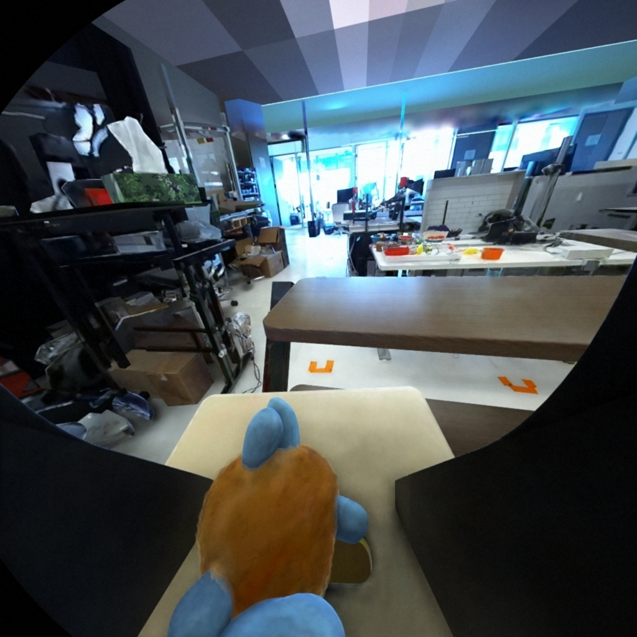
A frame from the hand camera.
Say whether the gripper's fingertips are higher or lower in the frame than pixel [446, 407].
lower
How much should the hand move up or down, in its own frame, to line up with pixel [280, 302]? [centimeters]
up by 9.5
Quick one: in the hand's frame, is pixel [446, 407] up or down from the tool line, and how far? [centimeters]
down by 3.1
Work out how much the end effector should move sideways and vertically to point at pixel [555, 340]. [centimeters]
right by 17.2 and up by 5.9
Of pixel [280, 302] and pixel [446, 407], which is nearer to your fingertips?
pixel [280, 302]
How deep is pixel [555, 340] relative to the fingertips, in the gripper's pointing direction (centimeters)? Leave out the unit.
5.7
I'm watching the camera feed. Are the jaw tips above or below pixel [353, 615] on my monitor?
above
